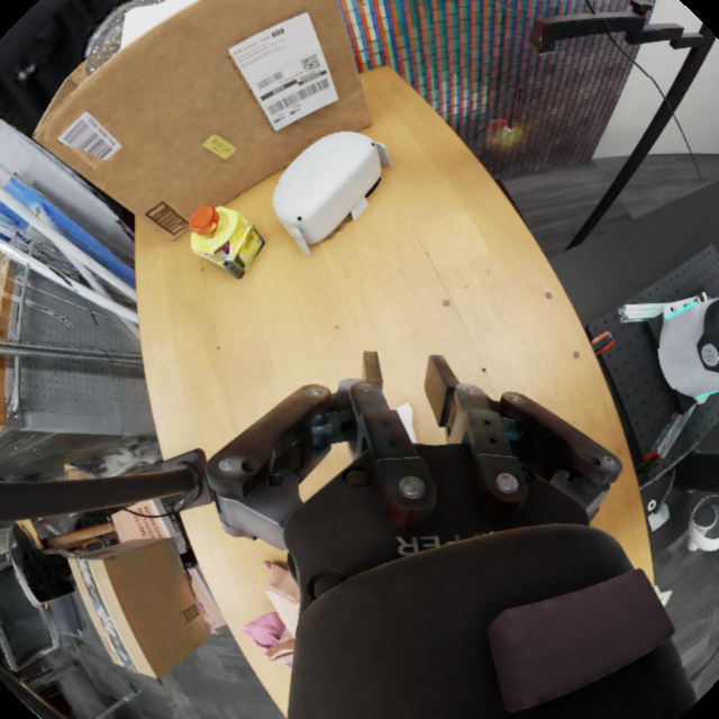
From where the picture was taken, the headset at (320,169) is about 0.355 meters away.
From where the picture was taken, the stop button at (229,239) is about 0.373 meters away.
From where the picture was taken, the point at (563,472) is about 0.094 meters away.
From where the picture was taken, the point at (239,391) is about 0.408 meters away.
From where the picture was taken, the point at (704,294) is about 0.332 meters away.
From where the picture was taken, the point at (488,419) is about 0.102 meters away.
